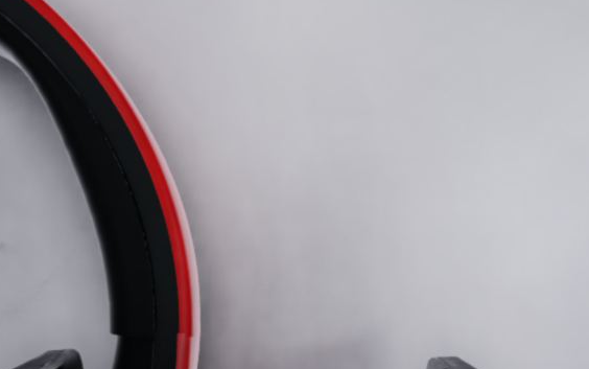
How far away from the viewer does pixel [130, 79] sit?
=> ~17.4 cm.
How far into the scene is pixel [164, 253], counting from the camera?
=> ~13.6 cm.
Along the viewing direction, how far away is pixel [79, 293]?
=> ~17.8 cm.
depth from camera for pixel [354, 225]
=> ~17.3 cm.
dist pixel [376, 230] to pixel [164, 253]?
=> ~5.6 cm.
